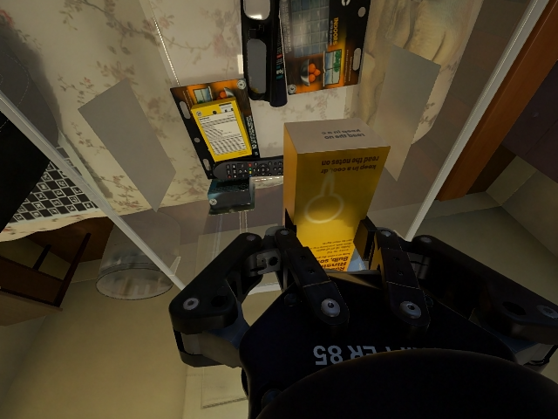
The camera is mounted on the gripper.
The estimated width of the yellow box at 230,126 is 81 millimeters.
From the black remote at 233,168 to the flat rectangular package at 221,90 it is 148 millimeters.
The flat printed package at 321,40 and the black remote at 233,168 differ in depth, and the closer of them is the flat printed package.
